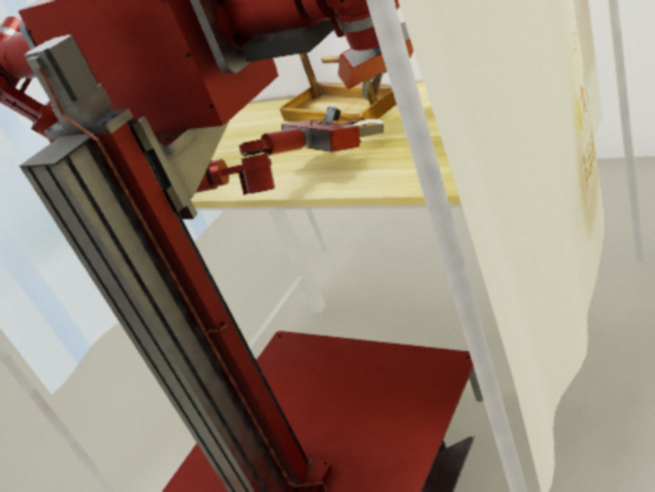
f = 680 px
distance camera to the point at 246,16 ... 0.921 m
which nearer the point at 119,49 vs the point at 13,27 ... The point at 119,49
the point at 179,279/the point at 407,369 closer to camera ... The point at 179,279
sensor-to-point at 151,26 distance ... 0.948 m
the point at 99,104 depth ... 0.967 m
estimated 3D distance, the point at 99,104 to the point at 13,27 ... 0.445 m
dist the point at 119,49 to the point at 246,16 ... 0.213 m
